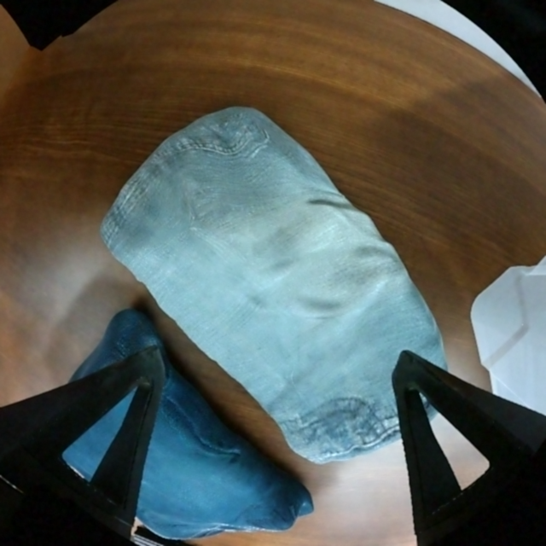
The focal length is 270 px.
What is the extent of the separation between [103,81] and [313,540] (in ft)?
1.975

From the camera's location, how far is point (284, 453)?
21.1 centimetres

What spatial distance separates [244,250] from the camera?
0.144 meters

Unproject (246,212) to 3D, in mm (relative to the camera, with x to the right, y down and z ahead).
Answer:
(-14, -32, 135)

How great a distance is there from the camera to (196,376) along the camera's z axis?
20.5 centimetres

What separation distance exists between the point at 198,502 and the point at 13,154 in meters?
0.424

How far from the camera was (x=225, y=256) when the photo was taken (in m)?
0.145

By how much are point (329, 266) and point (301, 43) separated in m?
0.197

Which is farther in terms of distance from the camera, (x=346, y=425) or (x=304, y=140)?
(x=304, y=140)

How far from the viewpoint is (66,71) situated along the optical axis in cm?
17.8

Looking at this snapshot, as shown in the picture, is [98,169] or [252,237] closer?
[252,237]

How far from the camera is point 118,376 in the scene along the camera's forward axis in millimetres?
66

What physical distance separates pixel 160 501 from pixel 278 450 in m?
0.127

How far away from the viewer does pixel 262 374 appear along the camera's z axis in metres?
0.173

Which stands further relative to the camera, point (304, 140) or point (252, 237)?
point (304, 140)

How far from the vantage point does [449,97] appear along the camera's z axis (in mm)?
170

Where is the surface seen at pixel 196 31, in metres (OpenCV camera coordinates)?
(-0.072, -0.228, 0.172)
